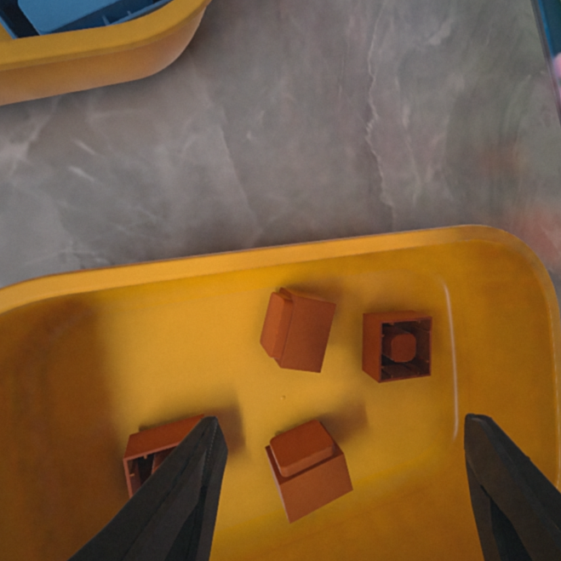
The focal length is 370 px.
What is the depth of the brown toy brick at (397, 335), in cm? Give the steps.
True size ≈ 3.7 cm
Opposite edges: (397, 310), (397, 380)
Apparent size = 380 − 310 = 70 px
Depth = focal length × true size ÷ apparent size = 370 × 3.7 ÷ 70 = 19.6 cm
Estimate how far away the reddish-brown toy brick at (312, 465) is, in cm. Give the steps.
True size ≈ 3.4 cm
Opposite edges: (275, 483), (343, 452)
Apparent size = √((343 − 275)² + (483 − 452)²) = 75 px
Depth = focal length × true size ÷ apparent size = 370 × 3.4 ÷ 75 = 16.8 cm
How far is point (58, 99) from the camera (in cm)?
15.9
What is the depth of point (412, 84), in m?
0.22
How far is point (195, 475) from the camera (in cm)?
7.7
